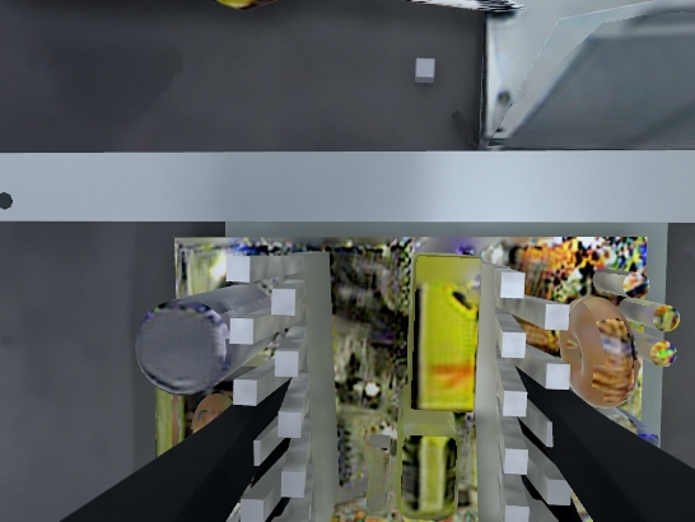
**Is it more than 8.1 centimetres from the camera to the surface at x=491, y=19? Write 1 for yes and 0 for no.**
1

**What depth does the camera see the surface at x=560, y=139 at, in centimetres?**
~11.7 centimetres

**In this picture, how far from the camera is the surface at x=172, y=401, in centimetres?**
~12.2 centimetres

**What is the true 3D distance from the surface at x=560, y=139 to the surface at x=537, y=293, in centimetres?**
~4.3 centimetres

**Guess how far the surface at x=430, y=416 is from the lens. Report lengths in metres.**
~0.103 metres

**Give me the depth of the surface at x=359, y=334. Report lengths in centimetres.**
~13.3 centimetres

